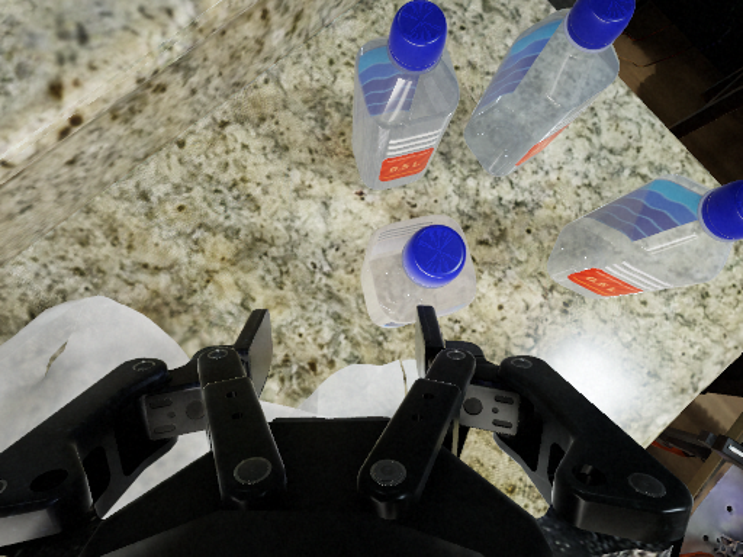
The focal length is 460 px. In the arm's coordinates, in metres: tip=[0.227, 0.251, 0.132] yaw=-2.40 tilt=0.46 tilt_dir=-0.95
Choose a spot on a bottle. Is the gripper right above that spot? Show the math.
Bottle: pixel (401, 145)
Where the gripper would land: (344, 333)
Gap right in the image ≈ 0.038 m
Gap up in the image ≈ 0.127 m
Image right, in the arm's axes = (cos(yaw), sin(yaw)) = (cos(-2.40), sin(-2.40)) = (-0.737, -0.675)
Image up, in the arm's axes = (-sin(yaw), cos(yaw)) = (0.675, -0.737)
Move = gap right × image right + gap up × image up = 0.038 × (-0.737, -0.675) + 0.127 × (0.675, -0.737) = (0.058, -0.119) m
New position = tip + move = (0.227, 0.251) + (0.058, -0.119) = (0.285, 0.132) m
Distance to move = √(0.058² + (-0.119)²) = 0.132 m
Lined up (within 0.02 m)? 0.132 ≥ 0.02, so no
